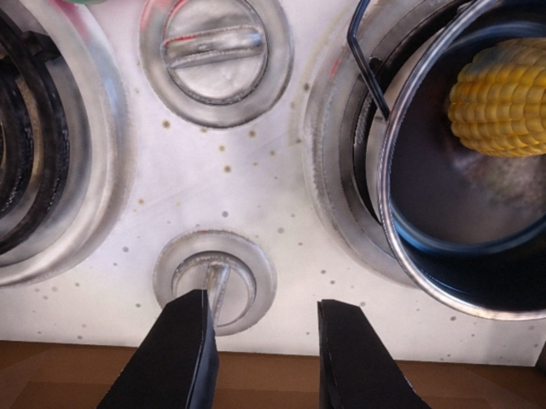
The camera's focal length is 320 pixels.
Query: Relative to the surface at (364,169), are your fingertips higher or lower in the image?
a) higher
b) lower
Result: b) lower
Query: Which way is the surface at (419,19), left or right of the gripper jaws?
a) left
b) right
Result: b) right
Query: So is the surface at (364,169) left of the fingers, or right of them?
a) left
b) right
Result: b) right
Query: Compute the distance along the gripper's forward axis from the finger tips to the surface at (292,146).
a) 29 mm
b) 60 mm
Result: b) 60 mm
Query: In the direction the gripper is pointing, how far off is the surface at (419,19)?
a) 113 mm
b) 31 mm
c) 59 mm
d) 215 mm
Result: c) 59 mm
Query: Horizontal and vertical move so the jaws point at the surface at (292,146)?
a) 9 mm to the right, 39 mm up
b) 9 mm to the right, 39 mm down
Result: a) 9 mm to the right, 39 mm up
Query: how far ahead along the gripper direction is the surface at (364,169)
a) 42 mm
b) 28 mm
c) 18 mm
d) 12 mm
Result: a) 42 mm
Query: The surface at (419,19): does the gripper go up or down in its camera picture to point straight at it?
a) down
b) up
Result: b) up
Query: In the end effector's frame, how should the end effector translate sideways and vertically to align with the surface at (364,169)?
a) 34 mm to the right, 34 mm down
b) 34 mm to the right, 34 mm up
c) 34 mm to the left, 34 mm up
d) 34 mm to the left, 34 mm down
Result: b) 34 mm to the right, 34 mm up
